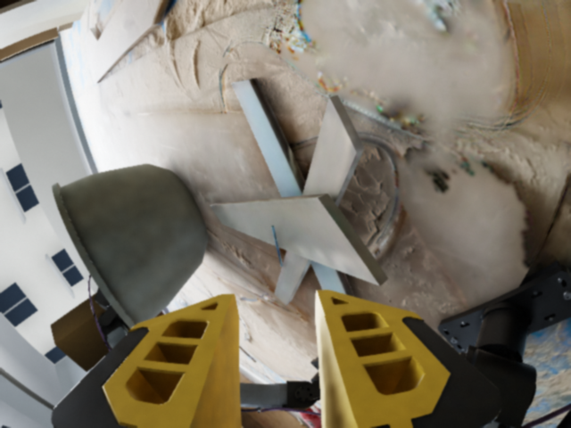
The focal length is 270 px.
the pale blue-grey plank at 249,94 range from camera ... 34 centimetres
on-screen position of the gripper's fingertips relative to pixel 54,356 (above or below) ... above
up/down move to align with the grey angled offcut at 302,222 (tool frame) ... down by 10 centimetres
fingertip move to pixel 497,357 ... right by 20 centimetres, down by 12 centimetres and forward by 1 centimetre
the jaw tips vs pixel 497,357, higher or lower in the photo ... higher
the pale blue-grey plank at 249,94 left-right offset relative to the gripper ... left by 3 centimetres
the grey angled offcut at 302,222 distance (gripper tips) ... 24 centimetres
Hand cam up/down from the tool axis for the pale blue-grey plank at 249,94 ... up
